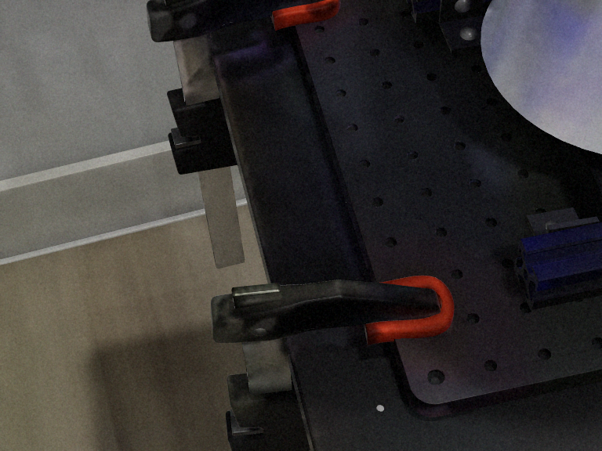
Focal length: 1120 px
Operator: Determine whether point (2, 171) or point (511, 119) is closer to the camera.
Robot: point (511, 119)
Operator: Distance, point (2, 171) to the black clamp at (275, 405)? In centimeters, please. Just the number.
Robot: 95.7
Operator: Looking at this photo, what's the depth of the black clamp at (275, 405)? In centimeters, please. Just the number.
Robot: 55.5
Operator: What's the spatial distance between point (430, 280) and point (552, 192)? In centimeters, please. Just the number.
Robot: 8.6
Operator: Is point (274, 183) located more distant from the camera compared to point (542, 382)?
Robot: Yes.
